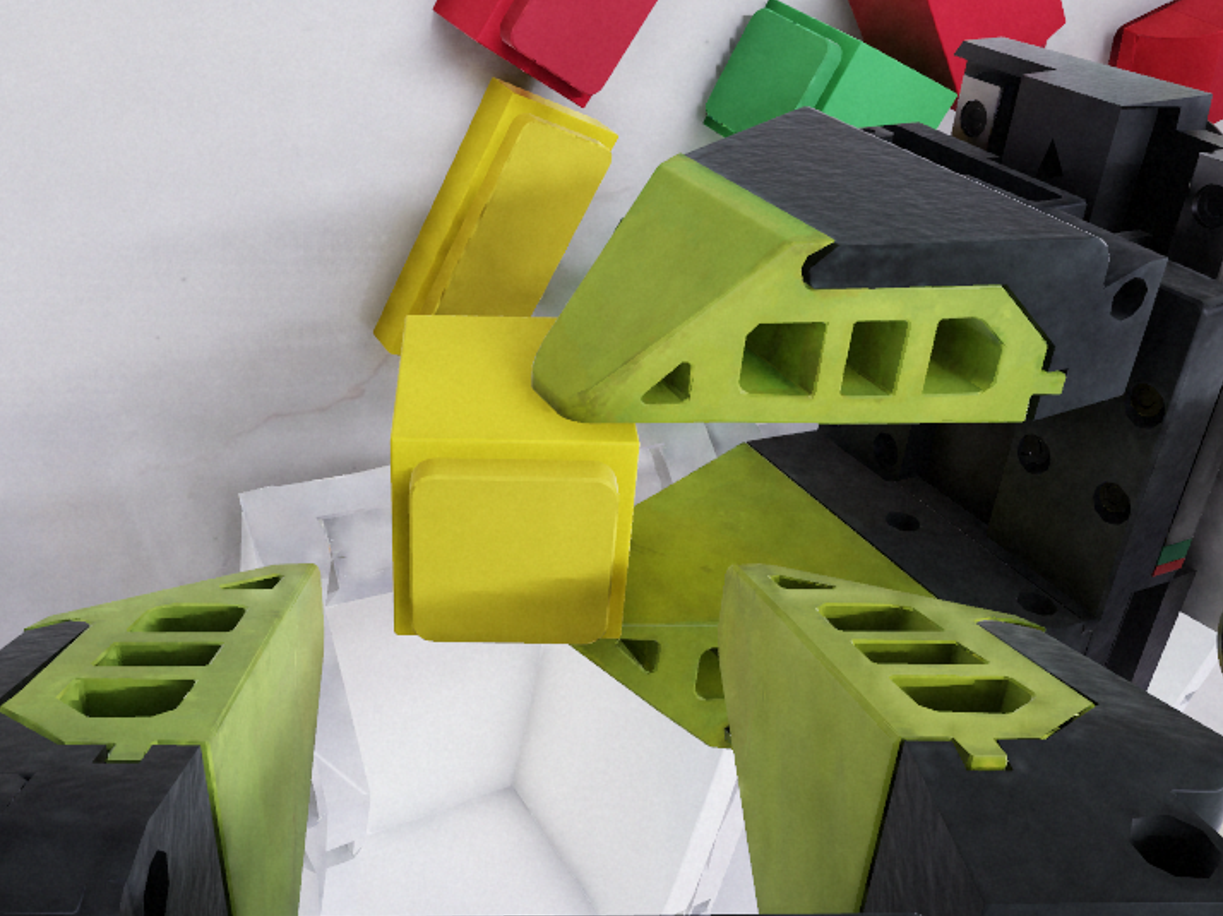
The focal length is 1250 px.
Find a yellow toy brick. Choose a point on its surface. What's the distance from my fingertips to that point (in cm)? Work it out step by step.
Where the fingertips would meet: pixel (524, 589), depth ≈ 16.3 cm
Yellow toy brick: pixel (555, 564), depth ≈ 16.3 cm
Ahead = object depth - fingertip depth = 16.3 - 16.3 = 0.0 cm
Right of the fingertips ≈ 0.4 cm
Down from the fingertips ≈ -0.3 cm
Distance = √(ahead² + right² + down²) = √(0.0² + 0.4² + (-0.3)²) = 0.5 cm
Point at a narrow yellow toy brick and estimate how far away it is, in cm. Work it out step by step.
Position in the image: (497, 226)
Edges: (432, 207), (556, 265)
Span in pixels = √((556 - 432)² + (265 - 207)²) = 137 px
Real span ≈ 3.2 cm
Depth = focal length × real span / span in pixels = 1250 × 3.2 / 137 = 29.2 cm
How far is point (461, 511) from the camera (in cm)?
15.9
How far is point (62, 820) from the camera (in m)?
0.084
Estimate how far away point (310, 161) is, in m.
0.259
